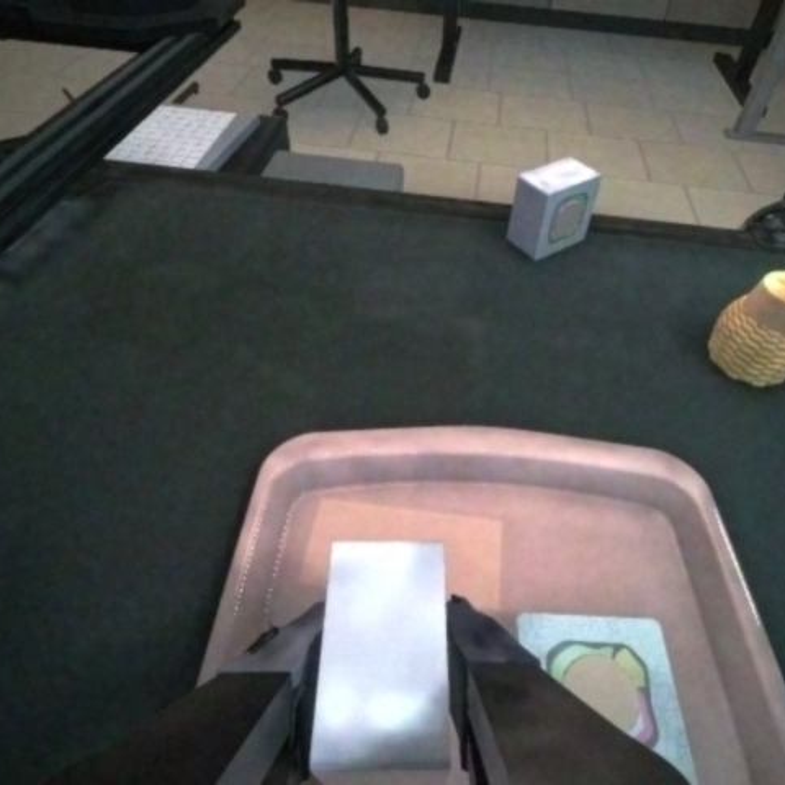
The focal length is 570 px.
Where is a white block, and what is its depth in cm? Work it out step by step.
Pixel: (373, 587)
Edges: (318, 663), (448, 663)
Size in pixels = 448 − 318 = 130 px
Actual size ≈ 2.1 cm
Distance from the camera = focal length × actual size ÷ size in pixels = 570 × 2.1 ÷ 130 = 9.2 cm
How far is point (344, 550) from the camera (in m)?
0.106
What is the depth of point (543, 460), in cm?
19.4
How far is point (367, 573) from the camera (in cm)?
10.4
